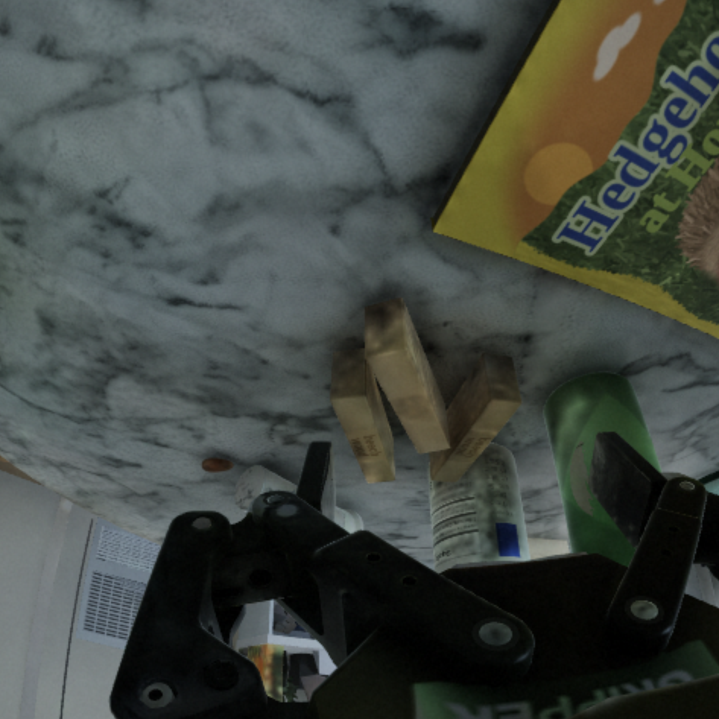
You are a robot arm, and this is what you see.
Q: Which is nearest the camera out of pixel [426, 704] and pixel [440, 69]?
A: pixel [426, 704]
Q: How long would a straight line from pixel [233, 146] to pixel [540, 202] be, in m?
A: 0.094
Q: Is the distance from the camera to pixel [72, 388] smaller than the distance from the camera to pixel [540, 202]? (Y/N)
A: N
